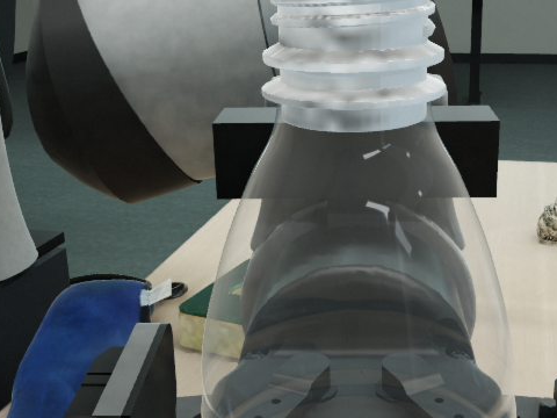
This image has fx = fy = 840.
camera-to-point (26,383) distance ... 54.5 cm.
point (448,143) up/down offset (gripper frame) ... 2.2 cm up.
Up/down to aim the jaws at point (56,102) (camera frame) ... Up.
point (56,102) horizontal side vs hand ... Left.
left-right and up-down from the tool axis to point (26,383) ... 21.0 cm to the left, then 19.9 cm down.
